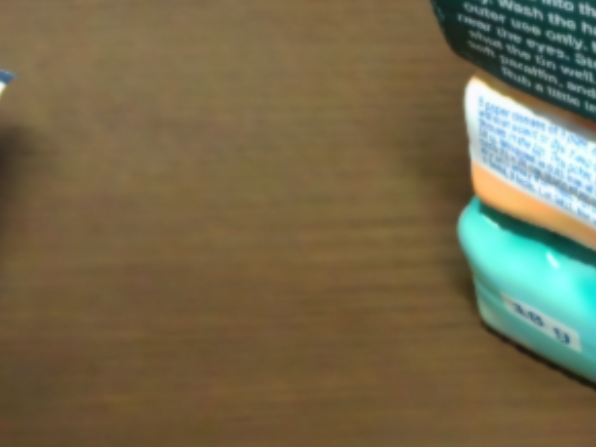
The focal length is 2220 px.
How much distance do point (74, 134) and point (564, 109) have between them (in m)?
0.11

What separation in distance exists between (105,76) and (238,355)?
69 millimetres

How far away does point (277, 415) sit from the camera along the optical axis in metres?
0.30

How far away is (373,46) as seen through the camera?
358 millimetres

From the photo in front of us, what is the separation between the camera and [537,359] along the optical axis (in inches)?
11.88

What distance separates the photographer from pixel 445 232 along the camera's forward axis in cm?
32.3

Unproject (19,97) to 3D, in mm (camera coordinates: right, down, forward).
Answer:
(-44, -20, 355)

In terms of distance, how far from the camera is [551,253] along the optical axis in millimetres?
286

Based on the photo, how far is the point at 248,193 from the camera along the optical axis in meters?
0.33

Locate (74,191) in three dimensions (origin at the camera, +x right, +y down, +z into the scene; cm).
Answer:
(-3.3, -0.5, 33.7)

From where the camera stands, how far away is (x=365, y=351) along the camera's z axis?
306 mm

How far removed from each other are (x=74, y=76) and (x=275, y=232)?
5.2 centimetres

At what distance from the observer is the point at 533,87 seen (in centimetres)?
26.1

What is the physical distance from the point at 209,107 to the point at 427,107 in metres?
0.03

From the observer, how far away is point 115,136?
34.6cm

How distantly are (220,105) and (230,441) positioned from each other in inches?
2.85

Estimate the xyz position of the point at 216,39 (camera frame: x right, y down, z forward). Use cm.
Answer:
(-1.3, -3.0, 36.3)

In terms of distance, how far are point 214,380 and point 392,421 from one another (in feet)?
0.09
